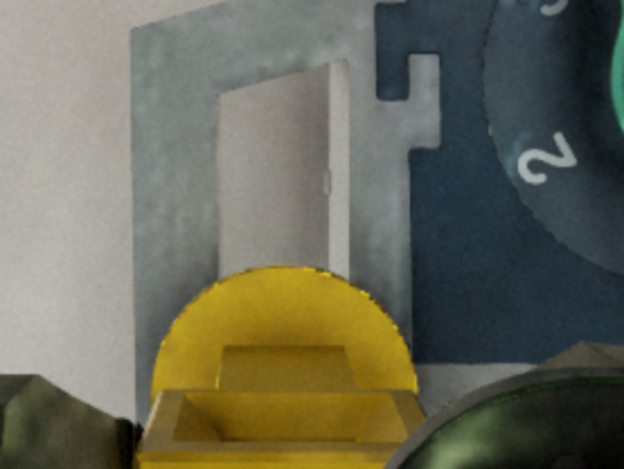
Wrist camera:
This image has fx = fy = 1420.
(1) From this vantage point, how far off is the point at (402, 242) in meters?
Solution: 0.246
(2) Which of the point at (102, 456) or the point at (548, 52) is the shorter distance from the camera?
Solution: point at (102, 456)
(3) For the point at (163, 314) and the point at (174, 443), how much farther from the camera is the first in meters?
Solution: 0.081
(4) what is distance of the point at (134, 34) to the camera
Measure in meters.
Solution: 0.240
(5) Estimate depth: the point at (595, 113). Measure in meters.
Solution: 0.236
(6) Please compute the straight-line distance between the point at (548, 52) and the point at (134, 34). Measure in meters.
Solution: 0.071
